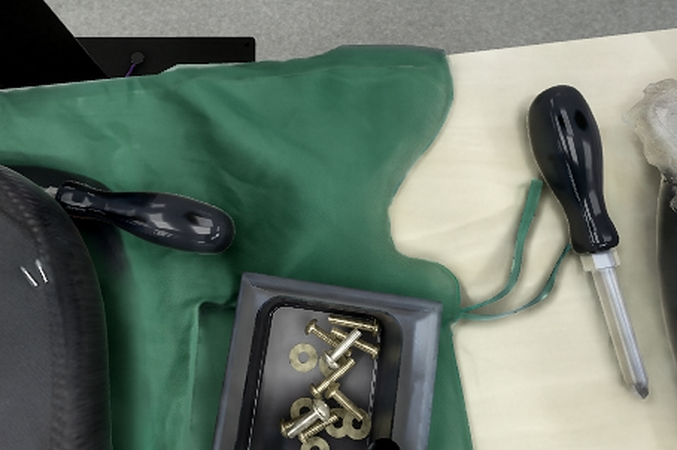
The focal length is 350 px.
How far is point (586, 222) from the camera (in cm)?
21.2
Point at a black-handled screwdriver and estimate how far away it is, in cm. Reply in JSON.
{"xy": [579, 178], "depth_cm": 21.0}
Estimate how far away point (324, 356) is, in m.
0.204
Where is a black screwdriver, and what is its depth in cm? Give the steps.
Pixel: (137, 215)
Endpoints: (132, 233), (142, 190)
Span in the image = √((142 - 132)² + (233 - 190)²) = 44 px
True span ≈ 2.6 cm
Depth = focal length · true span / span in the image = 350 · 2.6 / 44 = 20.7 cm
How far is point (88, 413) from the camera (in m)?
0.175
